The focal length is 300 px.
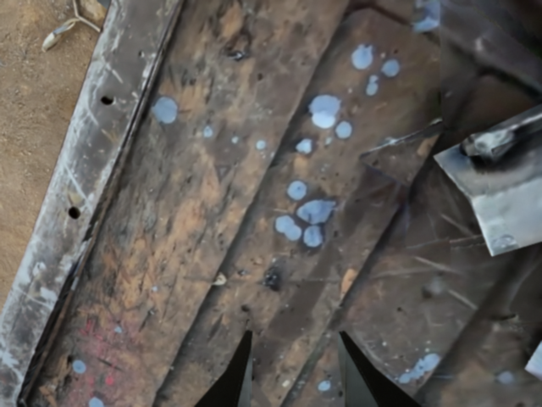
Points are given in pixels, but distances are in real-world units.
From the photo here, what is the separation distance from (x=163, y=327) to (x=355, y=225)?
0.132 meters

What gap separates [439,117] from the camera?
6.24 inches

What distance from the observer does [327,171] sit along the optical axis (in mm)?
166

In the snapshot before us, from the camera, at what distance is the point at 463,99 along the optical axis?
0.157 metres

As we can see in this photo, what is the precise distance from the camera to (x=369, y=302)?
0.179m

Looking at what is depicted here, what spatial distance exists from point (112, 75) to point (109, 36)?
19 millimetres

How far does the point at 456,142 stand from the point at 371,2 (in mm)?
86

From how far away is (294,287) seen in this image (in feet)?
0.586

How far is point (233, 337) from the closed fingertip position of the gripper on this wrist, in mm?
69

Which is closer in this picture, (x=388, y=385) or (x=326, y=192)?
(x=388, y=385)

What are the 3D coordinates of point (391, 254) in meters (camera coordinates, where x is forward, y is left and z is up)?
(0.174, -0.071, -0.030)

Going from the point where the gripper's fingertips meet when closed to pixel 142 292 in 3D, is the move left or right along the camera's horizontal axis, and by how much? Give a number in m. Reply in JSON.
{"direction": "left", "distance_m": 0.088}

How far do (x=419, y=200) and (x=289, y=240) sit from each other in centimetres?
7.8

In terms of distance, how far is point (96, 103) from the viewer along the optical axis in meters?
0.158

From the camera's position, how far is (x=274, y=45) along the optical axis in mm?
153

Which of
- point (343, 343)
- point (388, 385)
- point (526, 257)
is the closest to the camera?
point (388, 385)

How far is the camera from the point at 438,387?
0.192 m

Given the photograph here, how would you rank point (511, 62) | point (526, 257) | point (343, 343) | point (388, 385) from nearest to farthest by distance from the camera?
point (388, 385) → point (343, 343) → point (511, 62) → point (526, 257)

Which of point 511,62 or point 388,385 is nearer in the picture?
point 388,385

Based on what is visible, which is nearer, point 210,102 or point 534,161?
point 534,161

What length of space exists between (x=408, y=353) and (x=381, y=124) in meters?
0.142

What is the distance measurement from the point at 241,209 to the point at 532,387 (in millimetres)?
224

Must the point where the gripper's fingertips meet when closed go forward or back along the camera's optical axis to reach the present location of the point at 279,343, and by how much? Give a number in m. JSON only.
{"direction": "forward", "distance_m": 0.059}

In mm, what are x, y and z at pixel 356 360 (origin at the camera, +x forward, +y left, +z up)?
(104, -30, -55)

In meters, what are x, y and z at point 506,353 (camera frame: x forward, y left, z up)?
(0.189, -0.150, -0.096)

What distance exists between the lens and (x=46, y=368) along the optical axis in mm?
191

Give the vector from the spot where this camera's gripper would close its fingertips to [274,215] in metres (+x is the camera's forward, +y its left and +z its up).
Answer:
(0.043, 0.009, 0.061)
